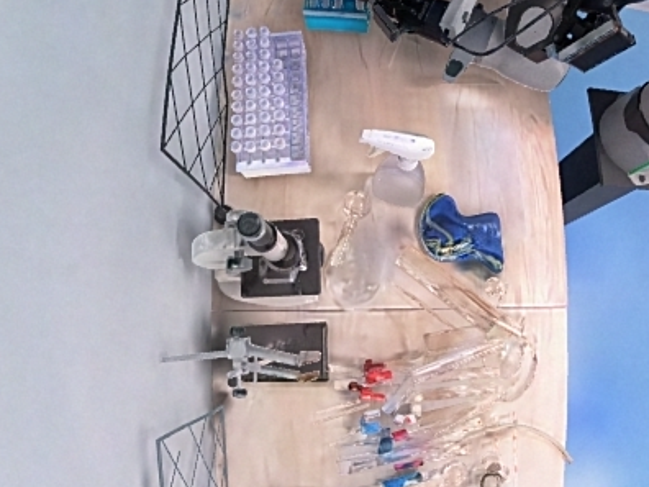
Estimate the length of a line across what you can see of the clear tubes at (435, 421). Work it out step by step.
Real size ≈ 17.8 cm
Endpoints: (419, 352), (444, 460)
Apparent size = √((444 - 419)² + (460 - 352)²) = 111 px
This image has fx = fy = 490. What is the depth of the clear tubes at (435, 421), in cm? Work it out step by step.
Distance from the camera = focal length × real size / apparent size = 490 × 17.8 / 111 = 78.6 cm
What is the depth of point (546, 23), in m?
0.587
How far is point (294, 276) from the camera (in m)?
0.695
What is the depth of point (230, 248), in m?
0.553
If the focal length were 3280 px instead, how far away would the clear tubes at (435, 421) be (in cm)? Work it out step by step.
Distance from the camera = focal length × real size / apparent size = 3280 × 17.8 / 111 = 526.0 cm
